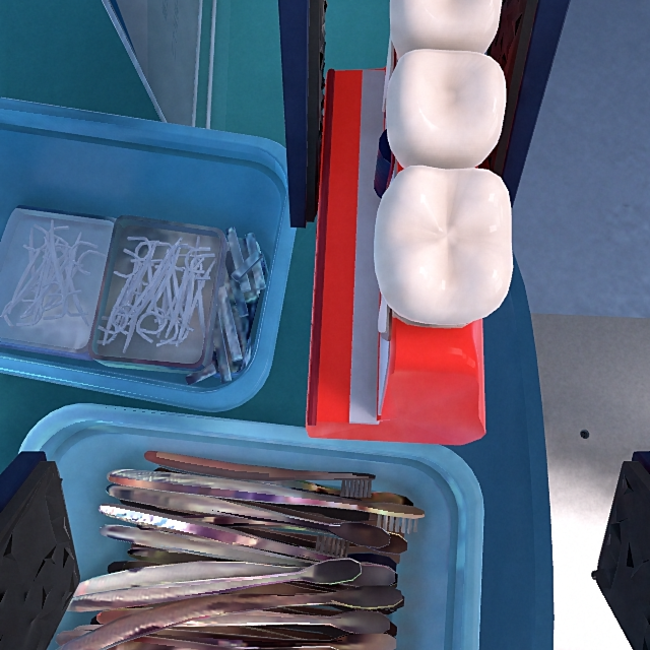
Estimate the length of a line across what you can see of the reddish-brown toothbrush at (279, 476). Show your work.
Real size ≈ 12.8 cm
Opposite edges: (154, 463), (371, 486)
Size in the image = √((371 − 154)² + (486 − 463)²) = 218 px
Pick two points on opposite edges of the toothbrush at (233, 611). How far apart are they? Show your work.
Real size ≈ 16.2 cm
Opposite edges: (88, 632), (395, 588)
Size in the image = √((395 − 88)² + (632 − 588)²) = 310 px
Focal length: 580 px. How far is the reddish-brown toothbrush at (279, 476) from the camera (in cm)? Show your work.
Distance from the camera = focal length × real size / size in the image = 580 × 12.8 / 218 = 34.1 cm
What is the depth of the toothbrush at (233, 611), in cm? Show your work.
Distance from the camera = focal length × real size / size in the image = 580 × 16.2 / 310 = 30.3 cm
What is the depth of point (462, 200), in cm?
8.7
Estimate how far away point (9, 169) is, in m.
0.395
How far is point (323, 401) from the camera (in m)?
0.119
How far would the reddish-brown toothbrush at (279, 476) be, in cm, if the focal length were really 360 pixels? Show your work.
Distance from the camera = focal length × real size / size in the image = 360 × 12.8 / 218 = 21.1 cm
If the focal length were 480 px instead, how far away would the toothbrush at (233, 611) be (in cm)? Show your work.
Distance from the camera = focal length × real size / size in the image = 480 × 16.2 / 310 = 25.1 cm
